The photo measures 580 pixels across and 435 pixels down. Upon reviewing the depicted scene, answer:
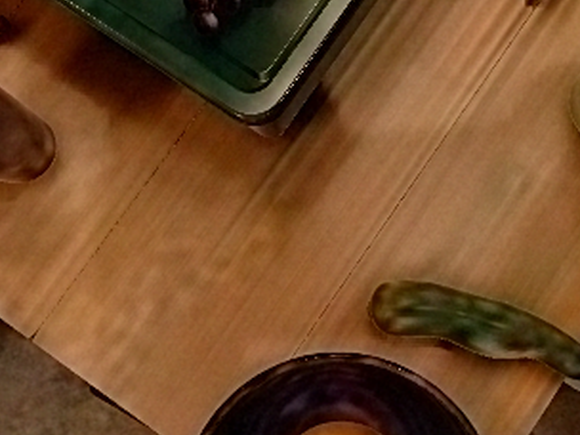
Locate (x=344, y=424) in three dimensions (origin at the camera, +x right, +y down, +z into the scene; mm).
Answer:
(25, 96, 165)

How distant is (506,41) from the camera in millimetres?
262

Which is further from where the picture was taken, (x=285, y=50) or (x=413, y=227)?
(x=285, y=50)

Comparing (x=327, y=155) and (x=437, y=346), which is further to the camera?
(x=327, y=155)

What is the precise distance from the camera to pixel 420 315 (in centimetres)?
20.4

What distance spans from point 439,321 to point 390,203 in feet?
0.280

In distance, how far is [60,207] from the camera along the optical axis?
27.8 cm

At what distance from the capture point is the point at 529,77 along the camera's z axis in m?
0.256

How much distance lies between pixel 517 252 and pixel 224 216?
198mm

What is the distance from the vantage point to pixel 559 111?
0.250 meters

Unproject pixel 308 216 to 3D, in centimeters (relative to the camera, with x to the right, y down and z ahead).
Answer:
(1.3, 0.1, 25.7)

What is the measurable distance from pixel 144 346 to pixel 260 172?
0.454ft

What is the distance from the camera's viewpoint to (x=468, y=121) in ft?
0.839

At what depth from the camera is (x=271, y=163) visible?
266mm

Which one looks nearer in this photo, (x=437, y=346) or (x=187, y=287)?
(x=437, y=346)

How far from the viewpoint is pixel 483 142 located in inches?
9.92

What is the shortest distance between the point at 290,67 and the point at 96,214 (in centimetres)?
16.9
